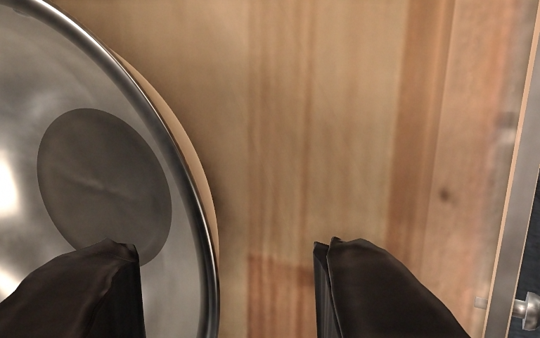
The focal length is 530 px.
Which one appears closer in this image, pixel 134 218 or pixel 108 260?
pixel 108 260

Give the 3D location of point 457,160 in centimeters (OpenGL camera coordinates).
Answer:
(3.3, 0.1, -9.3)

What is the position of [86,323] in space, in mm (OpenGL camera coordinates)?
(-22, -19, -64)

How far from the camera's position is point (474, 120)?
9.0 centimetres

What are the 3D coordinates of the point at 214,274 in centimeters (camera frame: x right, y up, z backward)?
(-0.9, -1.7, -8.3)

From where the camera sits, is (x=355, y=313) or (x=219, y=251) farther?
(x=219, y=251)

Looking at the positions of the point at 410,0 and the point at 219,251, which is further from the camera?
the point at 219,251

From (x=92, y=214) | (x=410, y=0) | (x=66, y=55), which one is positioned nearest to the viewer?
(x=410, y=0)

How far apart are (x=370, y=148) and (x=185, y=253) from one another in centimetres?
5.0

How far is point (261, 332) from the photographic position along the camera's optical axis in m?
0.123

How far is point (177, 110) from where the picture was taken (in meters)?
0.115

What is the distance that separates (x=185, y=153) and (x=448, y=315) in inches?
1.93

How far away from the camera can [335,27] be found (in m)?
0.096

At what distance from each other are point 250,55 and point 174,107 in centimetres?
2.2

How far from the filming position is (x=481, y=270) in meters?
0.097

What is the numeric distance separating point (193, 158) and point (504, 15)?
2.21 inches

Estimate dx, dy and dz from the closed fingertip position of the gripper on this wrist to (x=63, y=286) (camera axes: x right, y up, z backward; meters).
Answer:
(-0.021, 0.006, 0.018)

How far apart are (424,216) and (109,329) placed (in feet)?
0.194

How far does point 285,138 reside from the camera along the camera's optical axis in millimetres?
106

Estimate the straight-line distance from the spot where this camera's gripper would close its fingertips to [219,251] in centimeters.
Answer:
3.2

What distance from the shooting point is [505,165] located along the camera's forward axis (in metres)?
0.090

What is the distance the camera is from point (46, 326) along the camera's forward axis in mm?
64

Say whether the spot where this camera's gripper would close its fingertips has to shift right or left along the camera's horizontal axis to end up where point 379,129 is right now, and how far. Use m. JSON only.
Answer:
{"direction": "right", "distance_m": 0.027}

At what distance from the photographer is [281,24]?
10.0 centimetres

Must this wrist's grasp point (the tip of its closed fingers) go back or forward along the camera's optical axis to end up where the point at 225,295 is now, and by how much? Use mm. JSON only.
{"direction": "forward", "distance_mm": 35}

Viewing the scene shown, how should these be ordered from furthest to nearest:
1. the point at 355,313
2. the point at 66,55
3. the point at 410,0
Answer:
the point at 66,55 → the point at 410,0 → the point at 355,313
